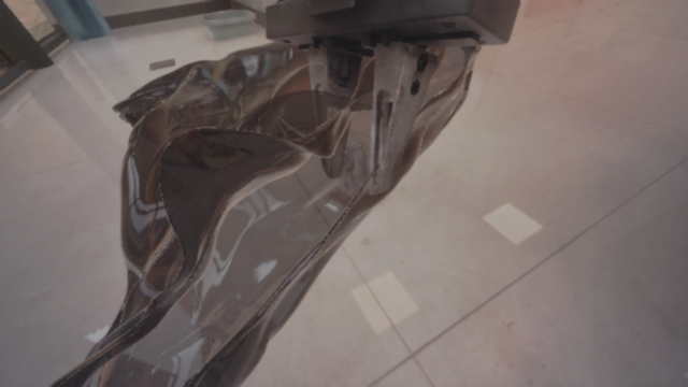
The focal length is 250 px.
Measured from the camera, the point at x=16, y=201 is 583 mm away.
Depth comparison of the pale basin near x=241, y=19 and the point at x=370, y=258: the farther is the pale basin near x=241, y=19.
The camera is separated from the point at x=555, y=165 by 531 mm.
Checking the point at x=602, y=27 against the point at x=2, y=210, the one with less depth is the point at x=2, y=210.
